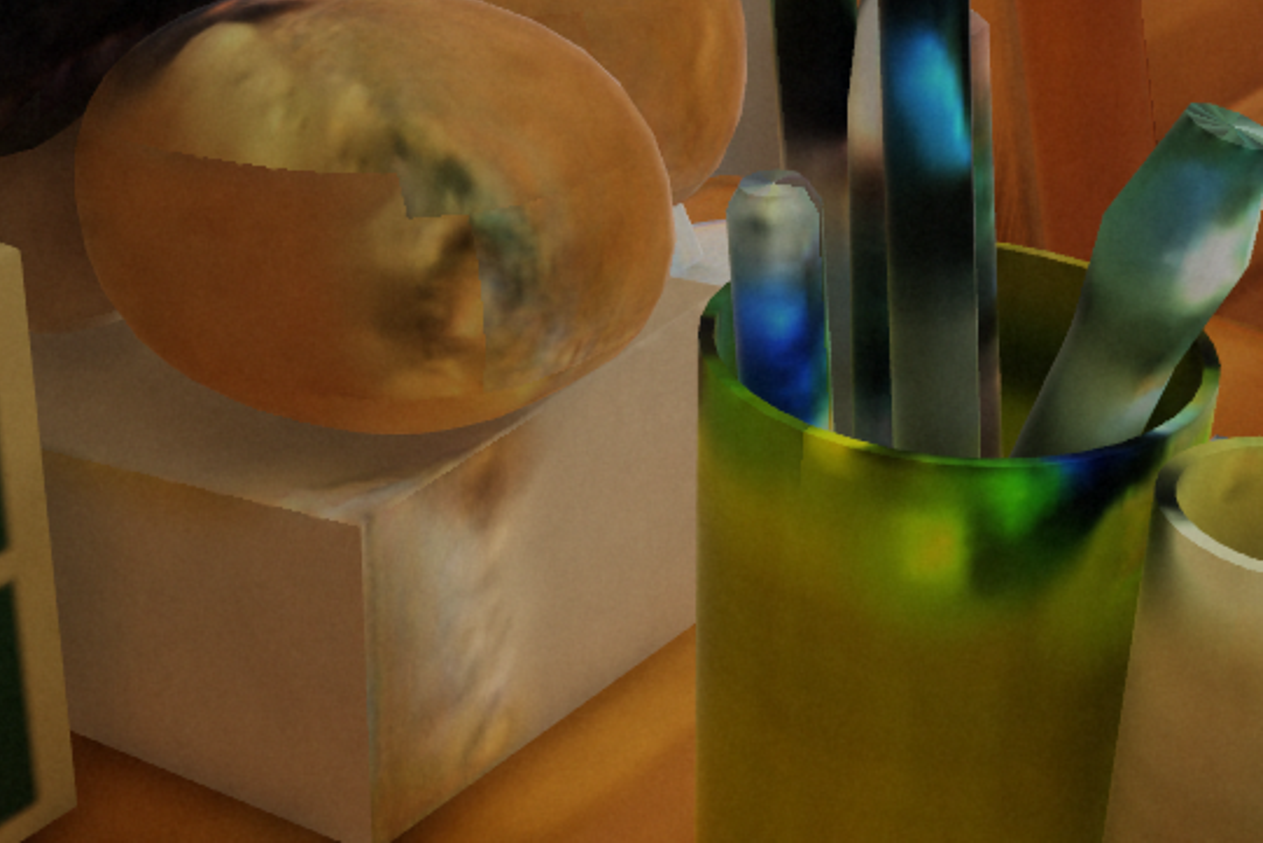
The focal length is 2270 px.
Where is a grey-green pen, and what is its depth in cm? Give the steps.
Pixel: (1168, 225)
Edges: (1088, 270), (1208, 317)
Apparent size = √((1208 − 1088)² + (317 − 270)²) = 129 px
Physical size ≈ 1.5 cm
Distance = focal length × physical size ÷ apparent size = 2270 × 1.5 ÷ 129 = 26.4 cm
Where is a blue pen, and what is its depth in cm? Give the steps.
Pixel: (771, 342)
Edges: (733, 303), (825, 298)
Apparent size = √((825 − 733)² + (303 − 298)²) = 92 px
Physical size ≈ 1.1 cm
Distance = focal length × physical size ÷ apparent size = 2270 × 1.1 ÷ 92 = 27.1 cm
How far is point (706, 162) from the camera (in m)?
0.454
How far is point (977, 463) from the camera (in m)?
0.258
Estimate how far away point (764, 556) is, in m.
0.277
